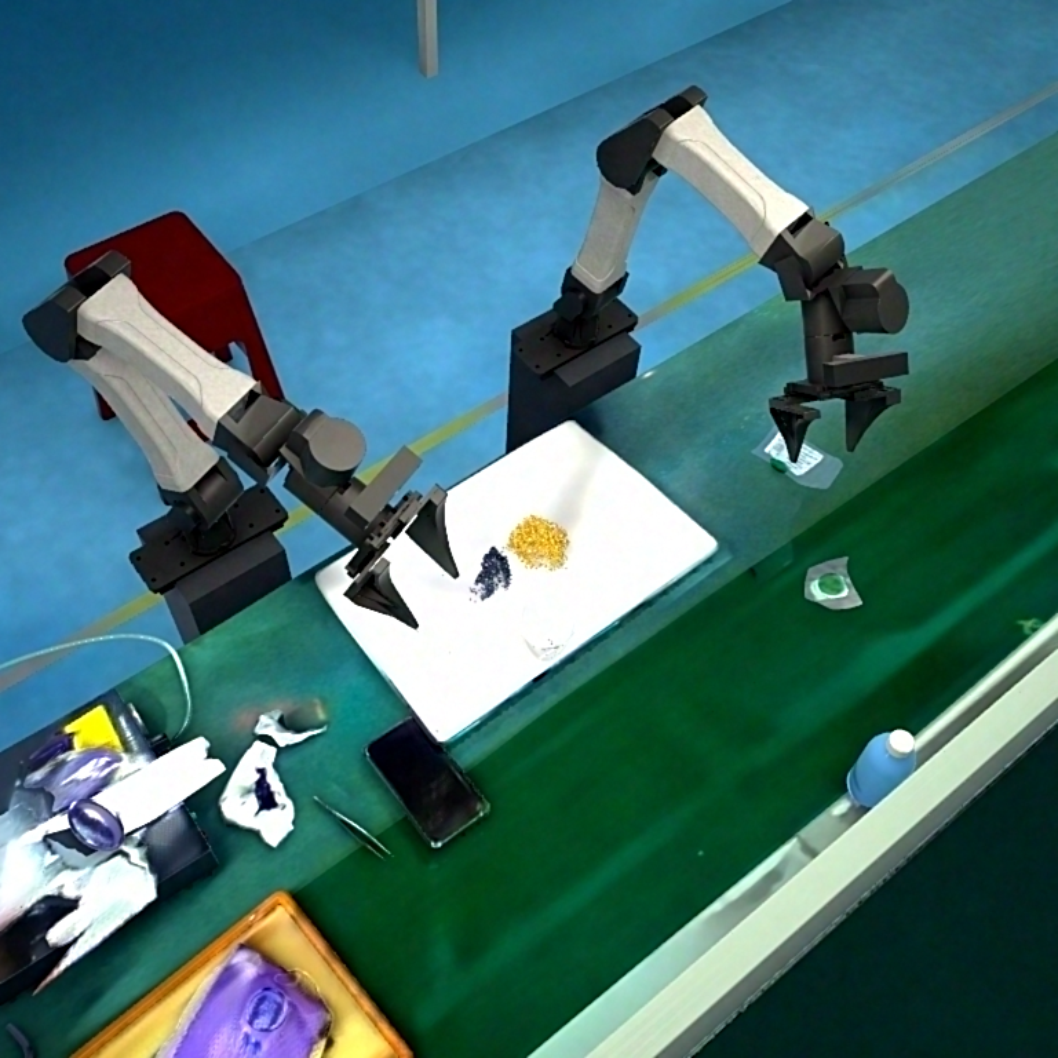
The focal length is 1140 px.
Find the true width of the black phone near column 397, row 751.
A) 4 cm
B) 8 cm
B
Longest visible extent of the black phone near column 397, row 751?
A) 10 cm
B) 15 cm
B
What's the z-distance of the dark grey machine near column 121, row 721 from the camera?
A) 258 cm
B) 366 cm
C) 128 cm
D) 181 cm
C
what's the real distance the dark grey machine near column 121, row 721 to the black phone near column 397, row 751
A) 62 cm
B) 250 cm
C) 31 cm
D) 124 cm
C
